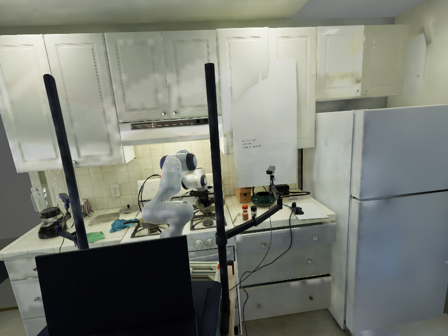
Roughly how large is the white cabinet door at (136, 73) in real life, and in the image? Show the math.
True span ~ 59.4 cm
Opposite edges: (132, 32), (142, 120)
Apparent span = sqrt((142 - 132)**2 + (120 - 32)**2) = 89 px
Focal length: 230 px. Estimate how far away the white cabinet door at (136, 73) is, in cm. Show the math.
Distance from the camera = focal length * true span / apparent span = 230 * 59.4 / 89 = 153.5 cm
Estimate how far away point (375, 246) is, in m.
1.511
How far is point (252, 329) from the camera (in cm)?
180.9
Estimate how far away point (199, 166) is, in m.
2.115
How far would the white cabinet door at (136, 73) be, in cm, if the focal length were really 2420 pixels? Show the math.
Distance from the camera = focal length * true span / apparent span = 2420 * 59.4 / 89 = 1615.1 cm
